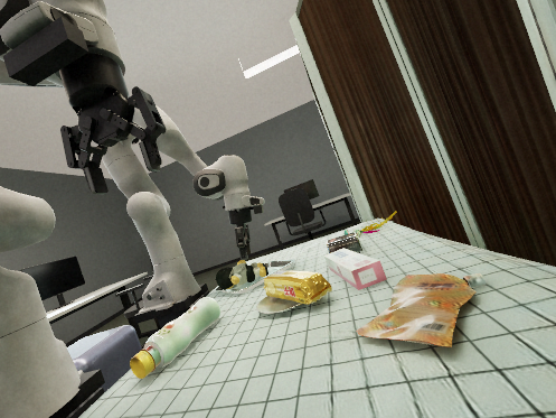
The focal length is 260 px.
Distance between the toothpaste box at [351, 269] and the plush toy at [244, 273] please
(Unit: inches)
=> 15.5 inches
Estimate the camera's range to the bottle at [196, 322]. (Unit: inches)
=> 20.1 inches
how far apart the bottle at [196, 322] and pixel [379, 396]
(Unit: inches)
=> 14.8 inches
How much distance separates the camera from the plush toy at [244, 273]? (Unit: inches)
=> 31.5 inches
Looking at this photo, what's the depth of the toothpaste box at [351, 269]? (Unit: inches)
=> 20.1 inches
